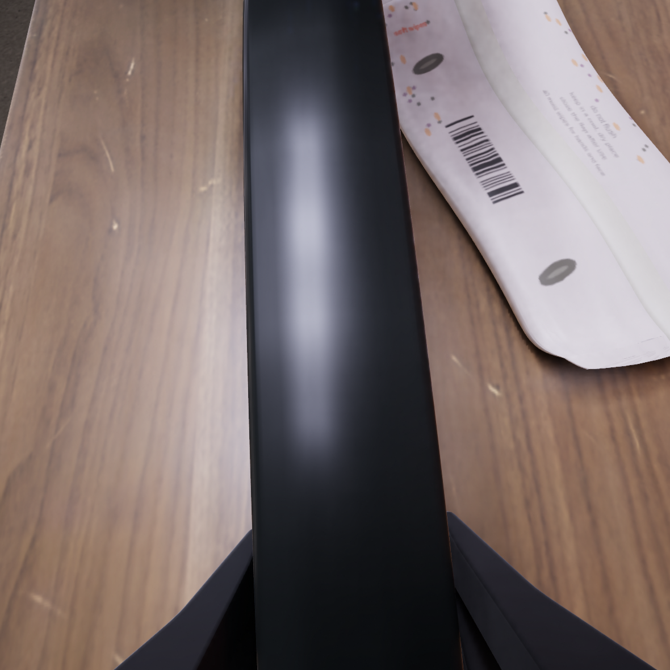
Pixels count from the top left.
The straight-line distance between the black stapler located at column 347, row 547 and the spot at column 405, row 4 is 24.3cm.
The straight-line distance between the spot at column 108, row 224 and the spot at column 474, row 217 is 16.2cm.
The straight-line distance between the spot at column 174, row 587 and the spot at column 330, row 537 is 13.0cm.
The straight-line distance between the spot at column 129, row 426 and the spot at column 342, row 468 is 14.4cm.
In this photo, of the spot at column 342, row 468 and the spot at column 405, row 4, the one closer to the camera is the spot at column 342, row 468.
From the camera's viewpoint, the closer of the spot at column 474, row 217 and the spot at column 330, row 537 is the spot at column 330, row 537.
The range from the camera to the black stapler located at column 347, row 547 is 7.3cm.
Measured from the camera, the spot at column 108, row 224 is 22.0cm away.
